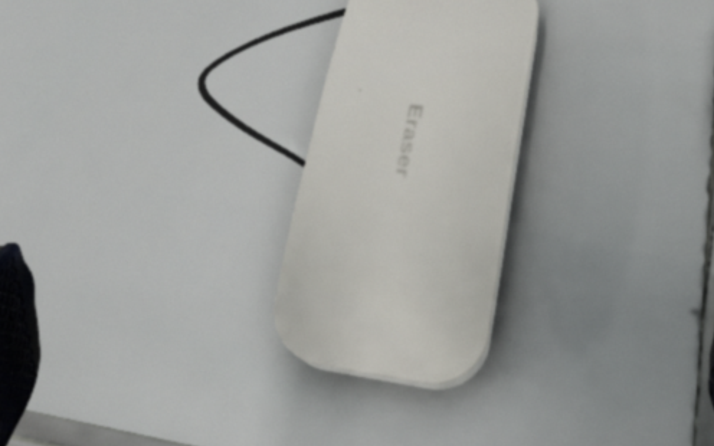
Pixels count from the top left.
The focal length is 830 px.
Please report the distance between the lens and the white eraser located at 418,99.
Answer: 23.8 cm
Depth reading at point 465,240?
Answer: 22.3 cm
What's the range from the camera to point 153,425?
Answer: 25.0 cm
